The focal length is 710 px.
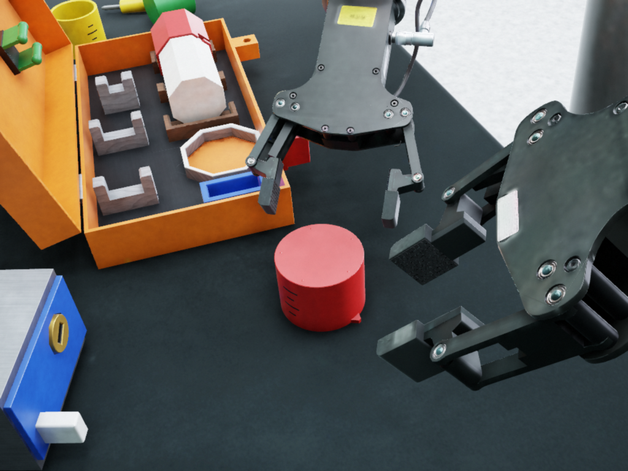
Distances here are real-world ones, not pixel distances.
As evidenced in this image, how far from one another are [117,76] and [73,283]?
0.892 ft

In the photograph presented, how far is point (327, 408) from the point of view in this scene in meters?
0.411

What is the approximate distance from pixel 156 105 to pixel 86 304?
0.776ft

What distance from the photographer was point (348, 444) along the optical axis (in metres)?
0.394

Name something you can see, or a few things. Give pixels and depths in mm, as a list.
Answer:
- canister (197, 95): 594 mm
- red beaker (316, 254): 444 mm

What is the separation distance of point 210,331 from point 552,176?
0.965 ft

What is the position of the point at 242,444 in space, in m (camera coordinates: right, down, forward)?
(-0.040, 0.117, 0.398)

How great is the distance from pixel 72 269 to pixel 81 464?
0.159 m

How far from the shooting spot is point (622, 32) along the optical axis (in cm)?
67.6

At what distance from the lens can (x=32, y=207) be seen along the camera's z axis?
0.457 meters

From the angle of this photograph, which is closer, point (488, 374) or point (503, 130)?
point (488, 374)

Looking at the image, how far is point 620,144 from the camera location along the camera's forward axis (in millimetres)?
196

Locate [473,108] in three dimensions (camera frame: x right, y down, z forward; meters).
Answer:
(0.428, -0.341, 1.917)

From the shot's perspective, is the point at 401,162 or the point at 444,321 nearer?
the point at 444,321

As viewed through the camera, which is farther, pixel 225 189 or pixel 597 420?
pixel 225 189

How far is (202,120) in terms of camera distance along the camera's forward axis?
1.985ft

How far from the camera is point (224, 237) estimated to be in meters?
0.517

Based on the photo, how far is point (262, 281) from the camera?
48.8cm
